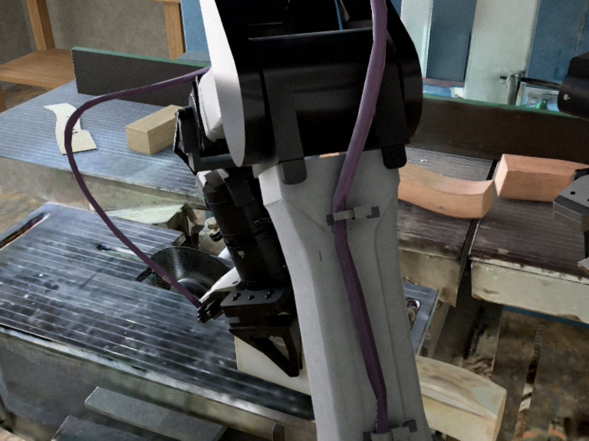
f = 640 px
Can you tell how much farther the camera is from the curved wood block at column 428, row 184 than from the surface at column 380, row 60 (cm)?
64.9 cm
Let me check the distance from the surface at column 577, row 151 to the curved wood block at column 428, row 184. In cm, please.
29.3 cm
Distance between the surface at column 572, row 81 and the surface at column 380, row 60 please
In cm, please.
51.2 cm
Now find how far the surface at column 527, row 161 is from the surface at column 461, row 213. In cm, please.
15.7 cm
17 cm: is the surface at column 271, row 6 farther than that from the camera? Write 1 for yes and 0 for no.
1
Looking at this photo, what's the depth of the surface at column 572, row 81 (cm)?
71.1 cm
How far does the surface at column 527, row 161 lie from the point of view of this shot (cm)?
98.8 cm
